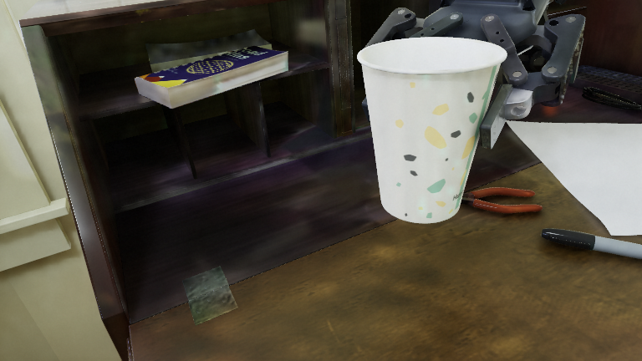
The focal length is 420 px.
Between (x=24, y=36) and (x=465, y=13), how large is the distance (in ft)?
1.472

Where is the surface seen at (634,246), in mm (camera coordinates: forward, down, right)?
(425, 68, 320)

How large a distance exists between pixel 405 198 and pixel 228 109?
62.4 centimetres

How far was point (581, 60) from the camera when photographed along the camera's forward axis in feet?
2.993

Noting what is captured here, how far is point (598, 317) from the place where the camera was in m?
0.374

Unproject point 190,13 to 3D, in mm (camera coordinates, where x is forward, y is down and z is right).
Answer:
(525, -210, -165)

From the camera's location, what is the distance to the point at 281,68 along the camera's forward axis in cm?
61.6

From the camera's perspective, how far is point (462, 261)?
1.454 feet

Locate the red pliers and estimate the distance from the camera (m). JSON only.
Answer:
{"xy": [495, 190], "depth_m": 0.534}

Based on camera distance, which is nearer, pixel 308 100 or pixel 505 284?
pixel 505 284

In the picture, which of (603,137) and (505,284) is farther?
(603,137)

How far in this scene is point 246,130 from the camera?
0.755 meters

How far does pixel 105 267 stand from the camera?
1.313 ft

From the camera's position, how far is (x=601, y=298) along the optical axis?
1.284 feet

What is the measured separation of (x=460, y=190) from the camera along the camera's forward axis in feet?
0.936

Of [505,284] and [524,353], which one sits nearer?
[524,353]

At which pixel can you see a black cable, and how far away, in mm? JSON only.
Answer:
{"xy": [621, 101], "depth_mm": 737}

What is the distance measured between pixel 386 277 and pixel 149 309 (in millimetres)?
241

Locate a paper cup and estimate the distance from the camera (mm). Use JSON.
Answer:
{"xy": [405, 87], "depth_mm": 238}

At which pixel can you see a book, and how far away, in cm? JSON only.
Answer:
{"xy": [216, 71], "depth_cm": 55.5}

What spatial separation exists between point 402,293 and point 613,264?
221 millimetres
